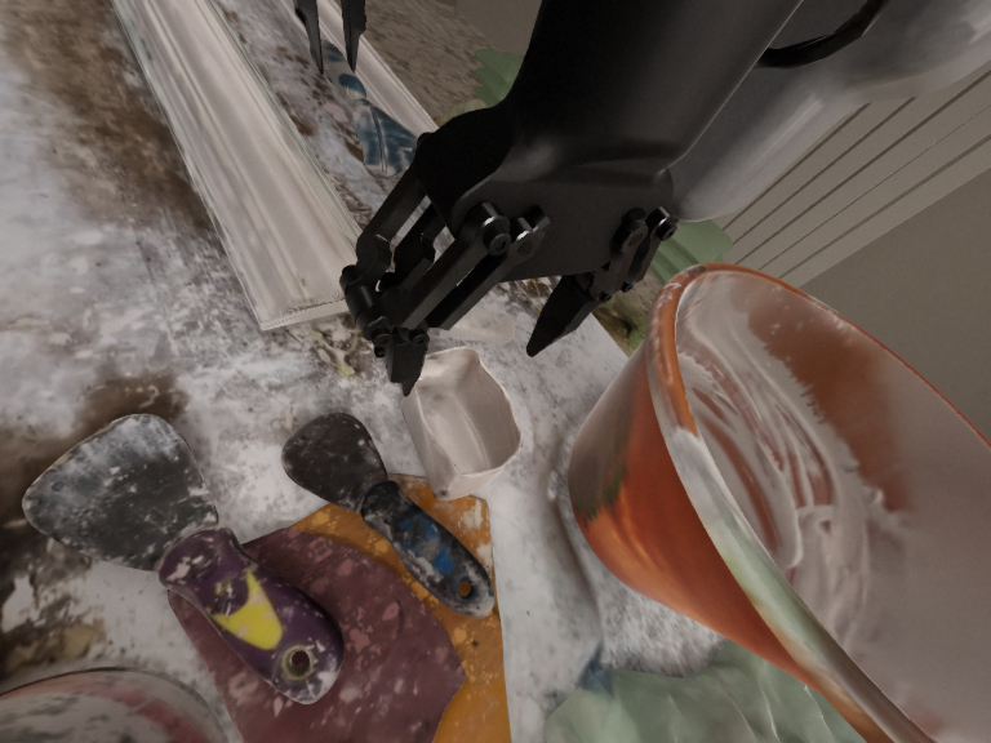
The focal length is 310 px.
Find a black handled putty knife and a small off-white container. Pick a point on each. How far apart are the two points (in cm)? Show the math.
Black handled putty knife: at (325, 471), depth ≈ 22.7 cm
Small off-white container: at (461, 446), depth ≈ 27.9 cm
Gap in the image plane ≈ 9.4 cm
Depth gap = 27.9 - 22.7 = 5.2 cm
Total distance = √(gap in the image plane² + depth gap²) = √(9.4² + 5.2²) = 10.7 cm
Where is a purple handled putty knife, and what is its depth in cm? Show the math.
Location: (154, 510)
Edges: (67, 452), (343, 636)
Size in pixels = √((343 - 67)² + (636 - 452)²) = 332 px
Actual size ≈ 19.8 cm
Depth = focal length · actual size / size in pixels = 310 · 19.8 / 332 = 18.5 cm
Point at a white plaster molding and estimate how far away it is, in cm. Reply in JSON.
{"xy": [214, 130], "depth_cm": 33.0}
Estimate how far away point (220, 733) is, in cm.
16.2
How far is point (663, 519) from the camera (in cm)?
16.4
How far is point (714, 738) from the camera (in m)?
0.21
